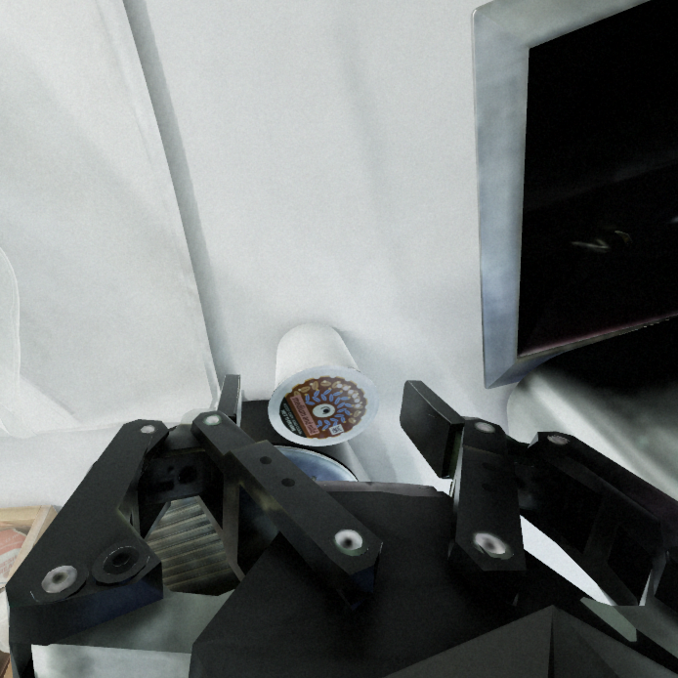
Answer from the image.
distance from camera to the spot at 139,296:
164mm
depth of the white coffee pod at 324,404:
173mm
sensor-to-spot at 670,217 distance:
365mm
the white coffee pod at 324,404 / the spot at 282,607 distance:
110mm
